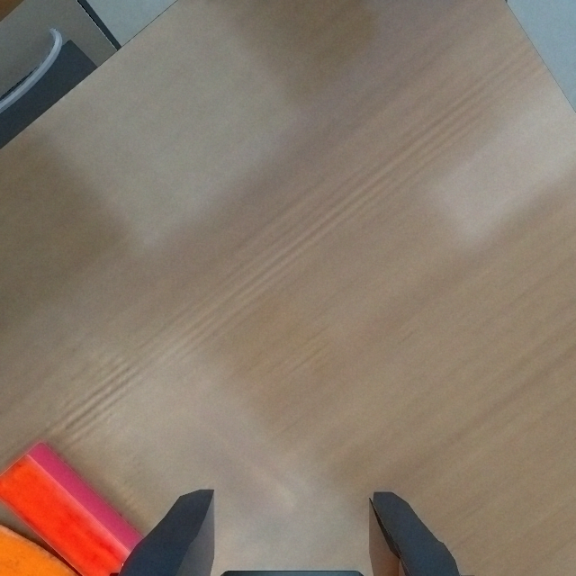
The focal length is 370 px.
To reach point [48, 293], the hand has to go left.
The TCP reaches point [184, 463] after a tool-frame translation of 2.4 inches left, 1.3 inches down and 3.1 inches forward.
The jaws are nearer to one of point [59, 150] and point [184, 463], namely point [184, 463].
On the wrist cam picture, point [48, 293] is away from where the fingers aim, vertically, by 2.6 inches up.
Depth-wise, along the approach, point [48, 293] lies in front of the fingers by 3.0 inches.
